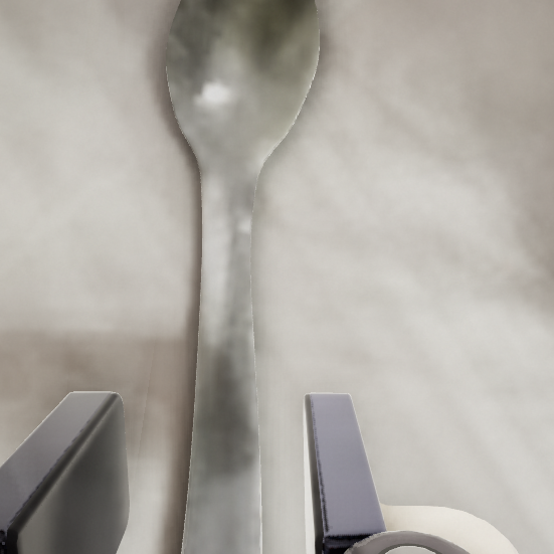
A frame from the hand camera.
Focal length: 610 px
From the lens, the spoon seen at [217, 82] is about 5 inches away.
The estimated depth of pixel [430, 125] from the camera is 5 inches.
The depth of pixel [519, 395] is 5 inches.
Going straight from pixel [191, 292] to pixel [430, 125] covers 2 inches.
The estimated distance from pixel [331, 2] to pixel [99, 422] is 4 inches.
